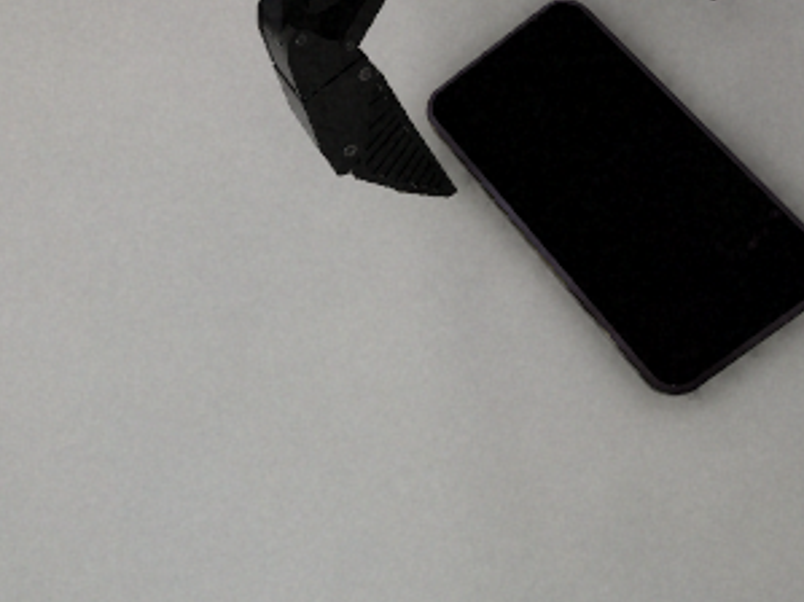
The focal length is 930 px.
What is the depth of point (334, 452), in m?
0.375
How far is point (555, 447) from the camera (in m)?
0.351
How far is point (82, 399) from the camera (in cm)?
41.5
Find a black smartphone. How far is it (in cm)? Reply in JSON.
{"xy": [652, 262], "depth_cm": 34.4}
